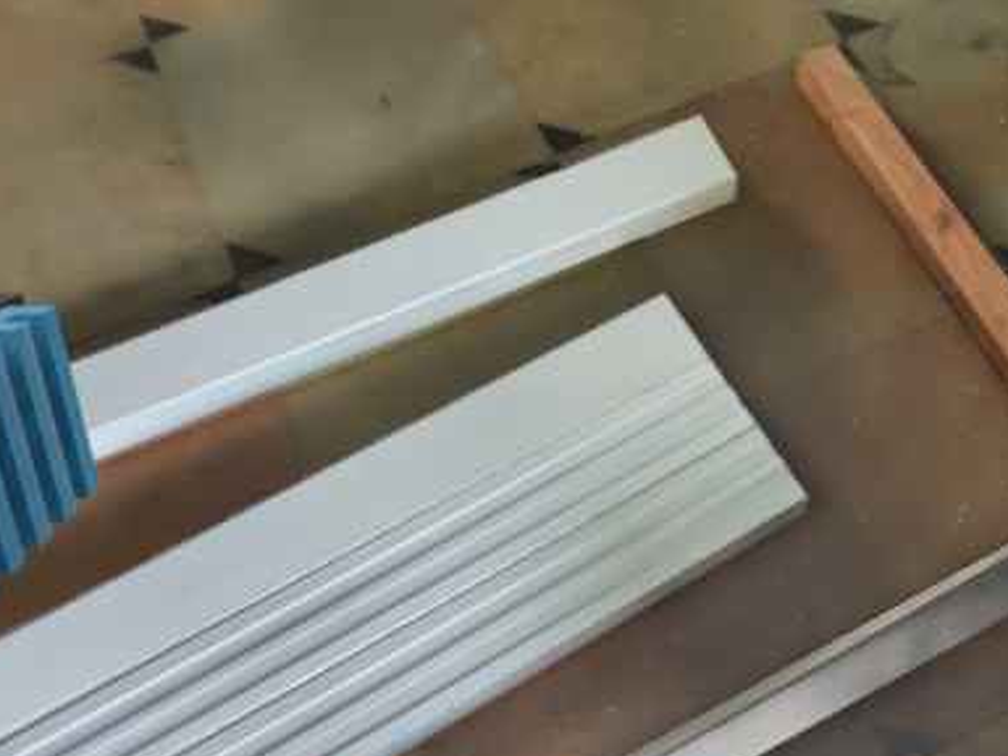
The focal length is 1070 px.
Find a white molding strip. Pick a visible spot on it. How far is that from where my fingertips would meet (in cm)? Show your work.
Where the fingertips would meet: at (634, 386), depth ~ 8.8 cm
White molding strip: at (513, 242), depth ~ 90.1 cm
Forward = object depth - fingertip depth = 90.1 - 8.8 = 81.3 cm
Right of the fingertips ~ -10.9 cm
Down from the fingertips ~ -16.1 cm
Straight-line distance = sqrt(forward**2 + right**2 + down**2) = sqrt(81.3**2 + (-10.9)**2 + (-16.1)**2) = 83.6 cm
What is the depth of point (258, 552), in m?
0.797
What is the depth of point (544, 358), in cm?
85.6
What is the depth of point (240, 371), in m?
0.860
